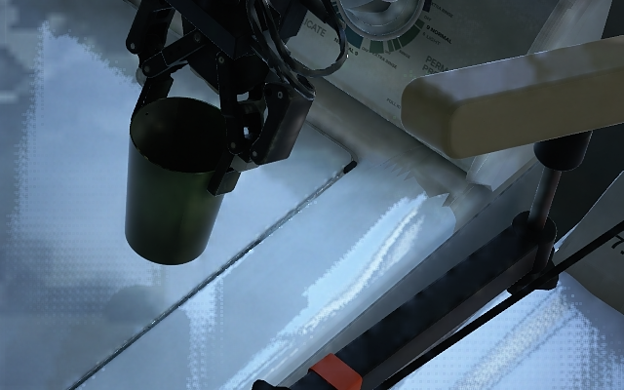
Prompt: Quick one: depth of the green cup at (x=175, y=235), in m? Roughly is fine. Digits only.
Response: 1.7

Prompt: How far back from the lens is the spot at (x=119, y=292), in m? Roughly is fine. Digits only.
Response: 1.8

Prompt: What's the range from the camera to the spot at (x=338, y=174), in m? Roughly is fine. Digits only.
Response: 1.9

Prompt: What's the distance to the spot at (x=597, y=381) from the camera position, in m? Roughly is fine. Digits only.
Response: 1.8

Prompt: Could you estimate how far the spot at (x=3, y=8) is from the camera, in m? Roughly is fine. Digits only.
Response: 1.9

